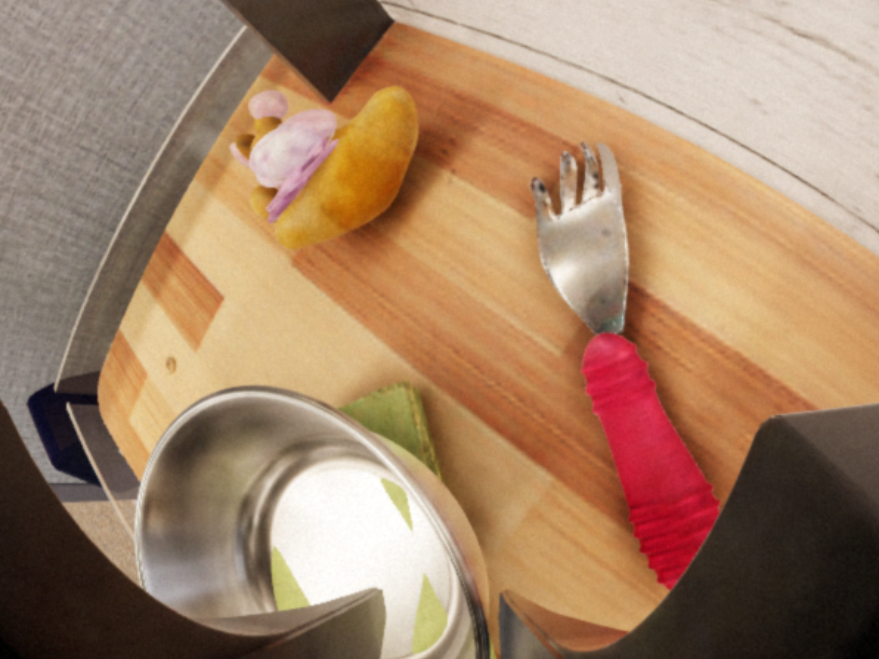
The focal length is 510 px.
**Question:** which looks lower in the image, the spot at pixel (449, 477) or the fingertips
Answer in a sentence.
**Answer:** The fingertips are lower in the image.

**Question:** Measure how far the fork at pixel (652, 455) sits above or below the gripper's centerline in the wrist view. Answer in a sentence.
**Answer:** Looking through the wrist camera, the vertical separation between the gripper's forward line and the fork is 3.0 centimeters up.

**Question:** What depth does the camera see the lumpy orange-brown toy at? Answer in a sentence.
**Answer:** From the viewpoint of this photo, the lumpy orange-brown toy is 15.0 centimeters away.

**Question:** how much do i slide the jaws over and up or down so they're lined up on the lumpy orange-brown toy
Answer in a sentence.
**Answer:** Relative to where the gripper currently aims, the lumpy orange-brown toy lies 2.9 centimeters to the left and 9.7 centimeters up.

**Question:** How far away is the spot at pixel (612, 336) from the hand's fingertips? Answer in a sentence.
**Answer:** The spot at pixel (612, 336) lies roughly 8.1 centimeters from the fingertips.

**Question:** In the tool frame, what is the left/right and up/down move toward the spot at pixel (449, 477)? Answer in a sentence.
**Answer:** Aligning the claw with the spot at pixel (449, 477) in the tool frame takes 0.1 centimeters to the right and 0.8 centimeters up.

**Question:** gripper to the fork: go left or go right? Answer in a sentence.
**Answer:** Horizontally, the fork is offset from the gripper to the right.

